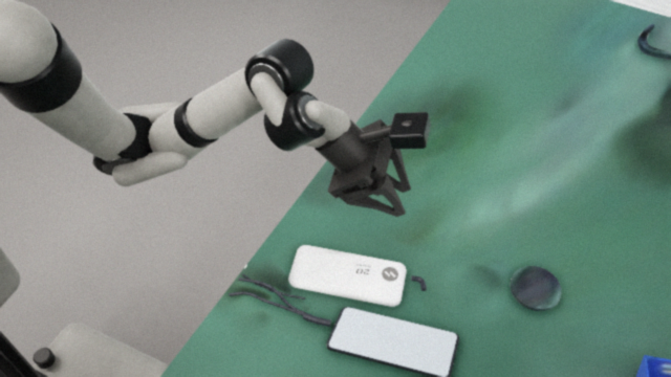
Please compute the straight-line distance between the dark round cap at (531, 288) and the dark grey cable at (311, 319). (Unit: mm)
312 millimeters

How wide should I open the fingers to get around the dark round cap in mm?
71 millimeters

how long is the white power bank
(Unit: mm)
161 millimeters

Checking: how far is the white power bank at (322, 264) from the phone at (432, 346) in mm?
193 millimeters

